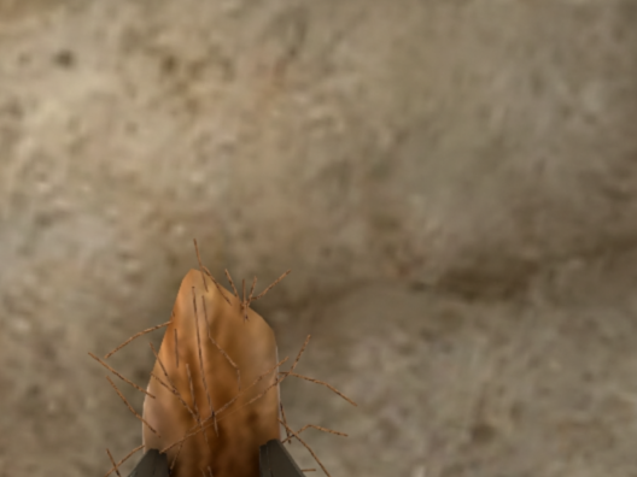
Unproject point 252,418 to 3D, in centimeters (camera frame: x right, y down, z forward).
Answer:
(-1.0, 2.9, 13.9)

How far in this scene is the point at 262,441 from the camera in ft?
0.46

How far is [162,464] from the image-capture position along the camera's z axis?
0.13 m

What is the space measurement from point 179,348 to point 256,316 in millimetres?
13

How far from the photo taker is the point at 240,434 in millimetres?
138

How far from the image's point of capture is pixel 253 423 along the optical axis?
0.14 metres

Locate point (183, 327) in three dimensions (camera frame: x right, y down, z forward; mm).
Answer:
(-21, 14, 137)

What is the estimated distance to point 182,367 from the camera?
0.14 metres

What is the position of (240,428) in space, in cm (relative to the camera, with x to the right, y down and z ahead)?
(-1.2, 3.0, 13.8)

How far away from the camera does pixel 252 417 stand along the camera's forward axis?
13.9cm

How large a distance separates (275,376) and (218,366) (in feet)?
0.03

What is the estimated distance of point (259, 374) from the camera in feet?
0.45

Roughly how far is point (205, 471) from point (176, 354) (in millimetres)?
20

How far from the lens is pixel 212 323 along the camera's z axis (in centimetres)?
13.6

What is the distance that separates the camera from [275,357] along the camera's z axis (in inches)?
5.57
